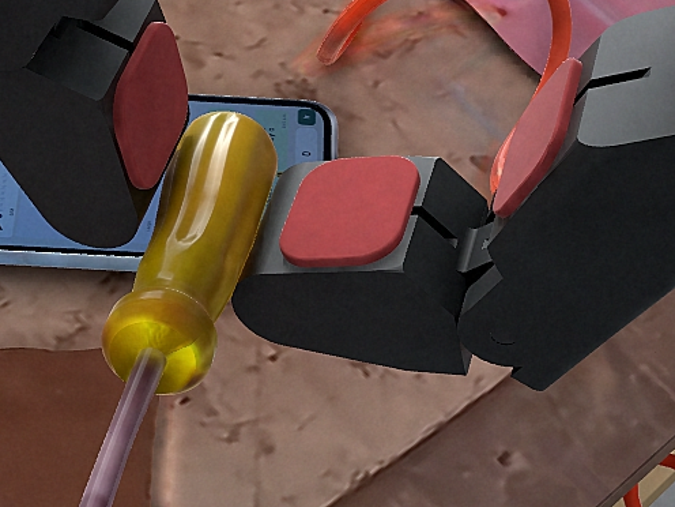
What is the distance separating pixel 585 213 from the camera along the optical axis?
0.315 metres

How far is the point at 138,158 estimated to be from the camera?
34.6 cm

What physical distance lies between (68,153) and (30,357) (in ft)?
0.661

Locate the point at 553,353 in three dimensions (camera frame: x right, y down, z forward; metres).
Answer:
(0.048, 0.022, 0.349)

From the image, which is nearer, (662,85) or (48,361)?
(662,85)

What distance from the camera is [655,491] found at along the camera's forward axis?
4.760 feet

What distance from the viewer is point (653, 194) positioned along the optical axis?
12.09 inches

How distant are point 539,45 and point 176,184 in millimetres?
311

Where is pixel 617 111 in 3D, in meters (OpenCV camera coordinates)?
(0.054, -0.028, 0.308)

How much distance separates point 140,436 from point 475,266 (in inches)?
8.08

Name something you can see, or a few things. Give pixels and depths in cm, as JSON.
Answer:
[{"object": "yellow handled screwdriver", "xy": [238, 157], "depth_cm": 37.2}]

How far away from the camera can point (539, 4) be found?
2.146 ft

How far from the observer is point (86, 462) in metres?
0.516

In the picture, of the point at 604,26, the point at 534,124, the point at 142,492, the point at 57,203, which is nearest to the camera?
the point at 534,124

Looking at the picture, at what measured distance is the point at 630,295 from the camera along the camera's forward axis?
32.9cm

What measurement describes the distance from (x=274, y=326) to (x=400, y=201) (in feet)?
0.142

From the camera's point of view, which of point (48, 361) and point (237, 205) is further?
point (48, 361)

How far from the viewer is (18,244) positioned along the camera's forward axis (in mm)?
559
